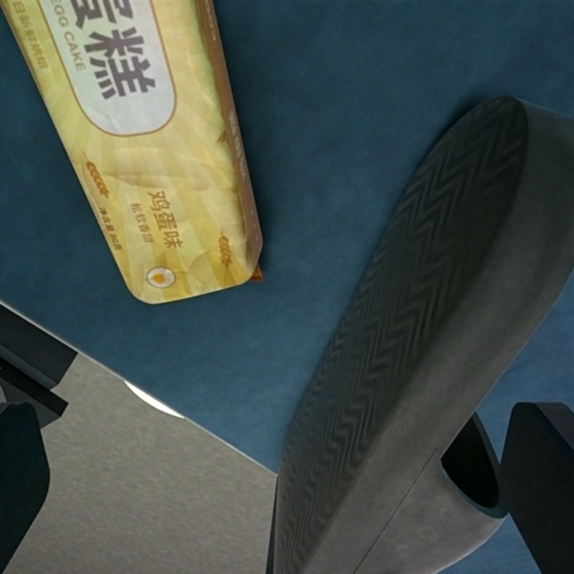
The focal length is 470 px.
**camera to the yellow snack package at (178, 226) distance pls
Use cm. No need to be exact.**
Maybe 18cm.

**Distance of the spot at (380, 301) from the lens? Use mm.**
189mm or so.

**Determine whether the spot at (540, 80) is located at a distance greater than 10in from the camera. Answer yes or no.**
no

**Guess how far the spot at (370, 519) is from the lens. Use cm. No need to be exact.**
The spot at (370, 519) sits about 18cm away.

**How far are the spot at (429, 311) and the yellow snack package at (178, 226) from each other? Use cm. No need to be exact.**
Straight line: 10cm.

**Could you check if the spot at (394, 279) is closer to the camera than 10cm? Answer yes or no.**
no

